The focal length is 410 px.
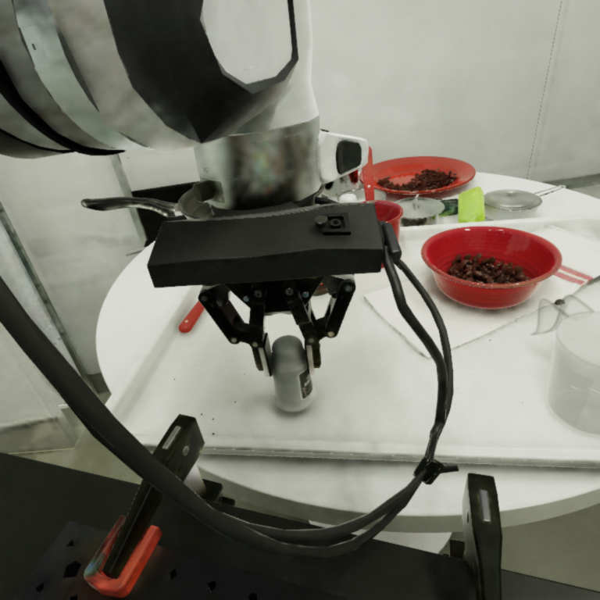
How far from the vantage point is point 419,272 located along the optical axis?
2.016 ft

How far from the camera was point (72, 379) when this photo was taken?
0.442 ft

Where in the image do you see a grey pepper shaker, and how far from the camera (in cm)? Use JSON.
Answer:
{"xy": [287, 369], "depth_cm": 37.8}

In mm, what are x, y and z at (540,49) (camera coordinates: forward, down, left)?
(1074, -659, -632)

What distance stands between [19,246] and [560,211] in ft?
4.43

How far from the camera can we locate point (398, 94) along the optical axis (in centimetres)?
109.1

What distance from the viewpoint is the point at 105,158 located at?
109.6 centimetres

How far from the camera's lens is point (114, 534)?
24.6 cm

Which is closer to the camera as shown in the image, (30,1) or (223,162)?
(30,1)

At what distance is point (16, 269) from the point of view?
1.21 m

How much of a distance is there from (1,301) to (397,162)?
3.394 ft

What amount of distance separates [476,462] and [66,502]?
12.76 inches

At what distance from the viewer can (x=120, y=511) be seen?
0.28 m

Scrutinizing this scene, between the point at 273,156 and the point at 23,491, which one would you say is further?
the point at 23,491

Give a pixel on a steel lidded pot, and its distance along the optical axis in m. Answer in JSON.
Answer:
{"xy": [508, 215], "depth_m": 0.717}

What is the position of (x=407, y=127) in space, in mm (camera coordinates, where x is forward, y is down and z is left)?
(1140, -481, -300)

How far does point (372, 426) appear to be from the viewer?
0.39m

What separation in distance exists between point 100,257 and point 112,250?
4.7cm
